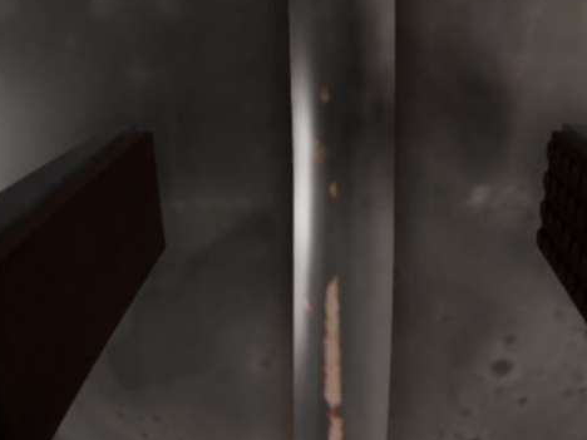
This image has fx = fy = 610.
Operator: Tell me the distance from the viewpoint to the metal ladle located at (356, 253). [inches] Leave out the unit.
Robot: 3.9
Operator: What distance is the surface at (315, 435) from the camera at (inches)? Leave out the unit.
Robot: 4.5
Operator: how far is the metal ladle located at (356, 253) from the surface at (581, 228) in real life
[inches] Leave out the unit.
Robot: 1.5
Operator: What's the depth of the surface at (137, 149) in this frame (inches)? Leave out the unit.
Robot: 3.4
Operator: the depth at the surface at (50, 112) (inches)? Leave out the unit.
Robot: 4.3
